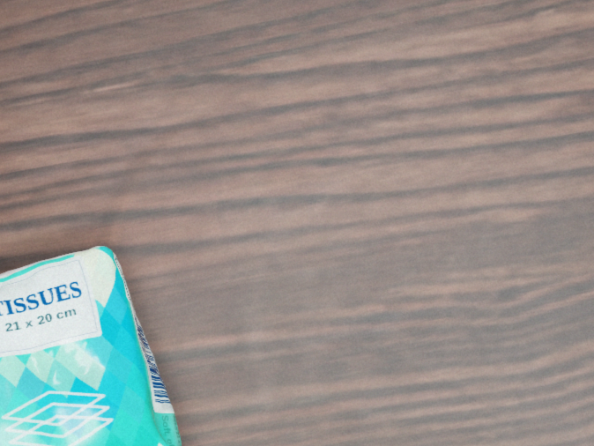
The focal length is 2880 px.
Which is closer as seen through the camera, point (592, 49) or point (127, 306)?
point (127, 306)

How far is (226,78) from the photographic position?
0.74 m

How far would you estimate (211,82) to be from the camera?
74.3 cm

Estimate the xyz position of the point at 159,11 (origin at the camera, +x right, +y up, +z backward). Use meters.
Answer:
(-0.036, 0.055, -0.749)

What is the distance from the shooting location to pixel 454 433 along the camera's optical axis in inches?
28.12

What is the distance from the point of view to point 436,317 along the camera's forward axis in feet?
2.38

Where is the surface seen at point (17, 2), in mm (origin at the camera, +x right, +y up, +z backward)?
(-73, 57, -747)

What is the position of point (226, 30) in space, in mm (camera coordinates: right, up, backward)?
(-18, 50, -749)

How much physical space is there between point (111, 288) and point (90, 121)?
58 mm

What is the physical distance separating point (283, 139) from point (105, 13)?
0.06 meters

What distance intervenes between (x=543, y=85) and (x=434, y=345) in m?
0.08

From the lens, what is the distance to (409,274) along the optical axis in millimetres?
728

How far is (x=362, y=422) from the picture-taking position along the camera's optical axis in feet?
2.34

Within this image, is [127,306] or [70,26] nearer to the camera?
[127,306]

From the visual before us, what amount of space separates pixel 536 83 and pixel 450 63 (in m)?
0.02

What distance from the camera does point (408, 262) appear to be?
73.0 cm

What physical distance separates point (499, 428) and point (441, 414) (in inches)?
0.59

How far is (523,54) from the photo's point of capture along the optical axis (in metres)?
0.75

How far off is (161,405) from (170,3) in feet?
0.38

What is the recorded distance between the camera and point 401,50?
2.463ft
